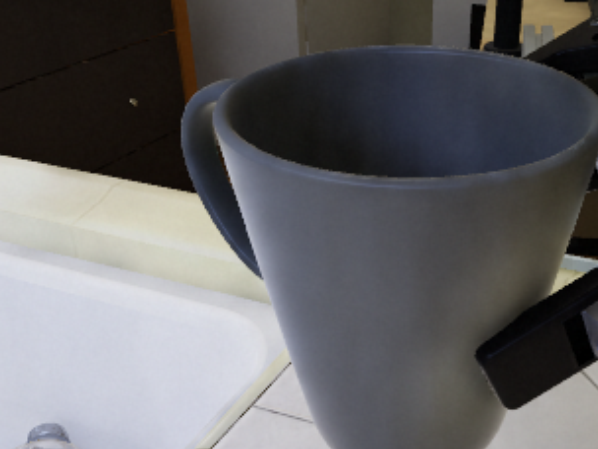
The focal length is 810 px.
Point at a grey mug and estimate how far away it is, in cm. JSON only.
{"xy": [347, 201], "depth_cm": 16.0}
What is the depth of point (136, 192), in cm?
53.6
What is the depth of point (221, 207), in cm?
24.8
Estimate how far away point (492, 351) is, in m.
0.188
